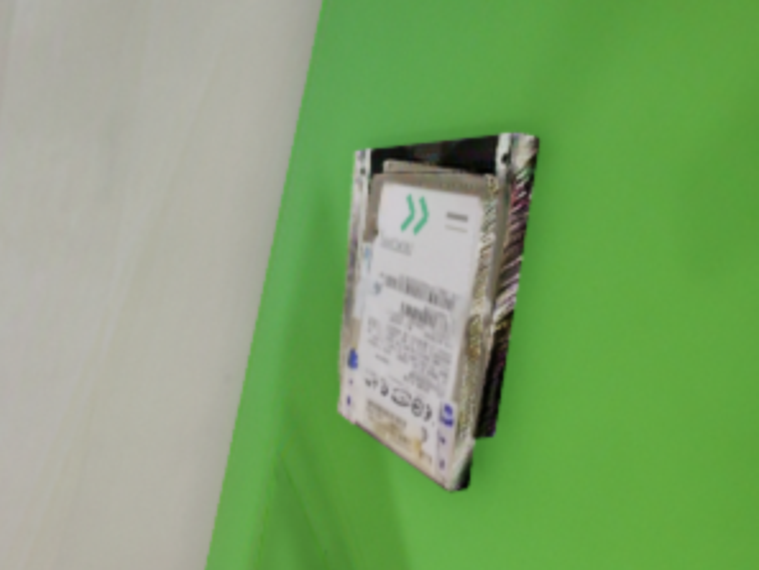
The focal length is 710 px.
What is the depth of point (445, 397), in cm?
22.2
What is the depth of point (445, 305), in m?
0.223
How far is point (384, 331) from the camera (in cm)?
24.9
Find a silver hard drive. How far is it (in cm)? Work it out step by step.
Pixel: (397, 392)
Edge pixels: (399, 457), (448, 140)
Size in pixels = sqrt((448 - 399)^2 + (457 - 140)^2) = 321 px
Real size: about 10.7 cm
Distance = focal length * real size / size in pixels = 710 * 10.7 / 321 = 23.7 cm
